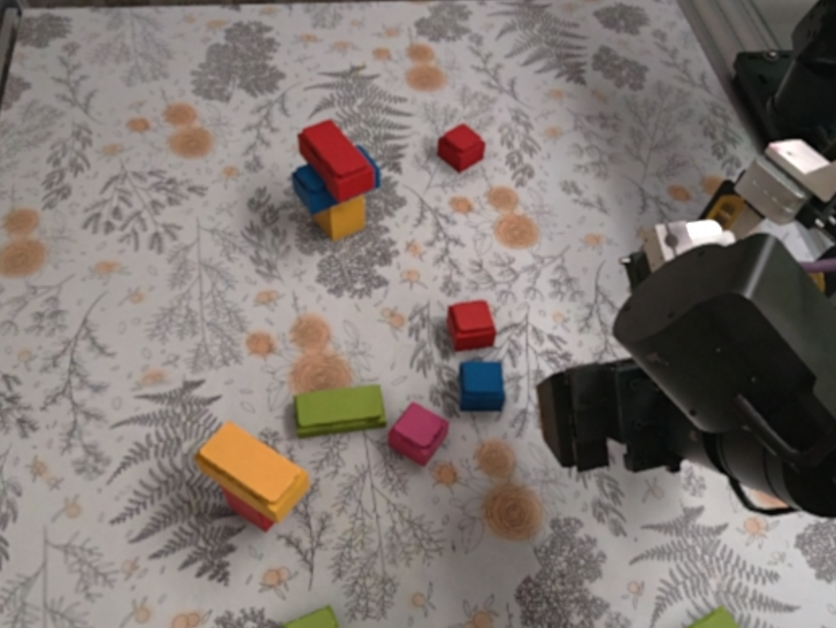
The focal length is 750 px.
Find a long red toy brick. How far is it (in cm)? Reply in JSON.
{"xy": [320, 147], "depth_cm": 56.6}
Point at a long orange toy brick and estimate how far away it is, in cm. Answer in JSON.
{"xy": [225, 456], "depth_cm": 45.0}
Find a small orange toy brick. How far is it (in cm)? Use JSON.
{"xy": [341, 221], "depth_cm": 61.4}
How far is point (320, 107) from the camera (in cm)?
71.3
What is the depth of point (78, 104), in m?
0.693
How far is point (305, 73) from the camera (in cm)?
73.8
